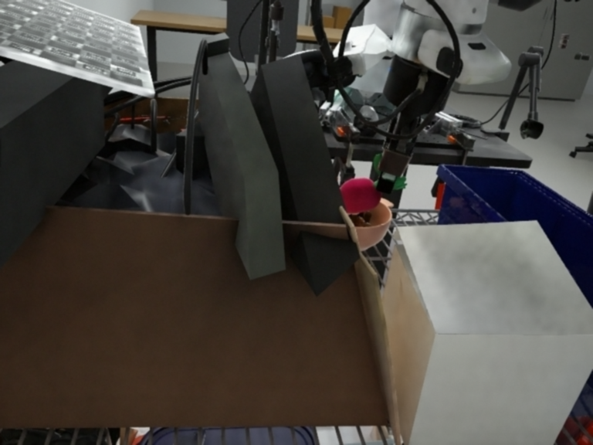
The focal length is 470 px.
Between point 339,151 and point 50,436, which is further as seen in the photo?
point 339,151

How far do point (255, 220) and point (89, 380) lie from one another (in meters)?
0.195

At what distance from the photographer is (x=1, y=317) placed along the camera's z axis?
0.336 meters

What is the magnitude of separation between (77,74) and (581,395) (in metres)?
0.487

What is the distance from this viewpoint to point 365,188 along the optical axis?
631 millimetres

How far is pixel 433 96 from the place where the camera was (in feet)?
1.716

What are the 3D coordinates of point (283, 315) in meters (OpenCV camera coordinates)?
(-0.009, 0.067, 0.341)

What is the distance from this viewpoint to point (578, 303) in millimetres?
380

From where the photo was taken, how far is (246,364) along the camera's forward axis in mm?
365

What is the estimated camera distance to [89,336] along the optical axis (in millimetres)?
342

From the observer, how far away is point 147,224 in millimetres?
304

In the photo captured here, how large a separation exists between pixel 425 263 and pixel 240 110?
0.196 meters

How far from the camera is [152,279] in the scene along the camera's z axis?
0.321 metres

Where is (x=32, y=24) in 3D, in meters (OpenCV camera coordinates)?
(-0.193, -0.145, 0.343)

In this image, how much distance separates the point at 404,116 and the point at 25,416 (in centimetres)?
46.8

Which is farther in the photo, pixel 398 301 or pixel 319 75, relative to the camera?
pixel 319 75

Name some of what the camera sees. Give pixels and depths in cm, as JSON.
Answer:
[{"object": "dark grey slab", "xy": [236, 123], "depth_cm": 32.5}]

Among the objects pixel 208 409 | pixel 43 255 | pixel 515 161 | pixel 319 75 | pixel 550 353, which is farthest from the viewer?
pixel 319 75
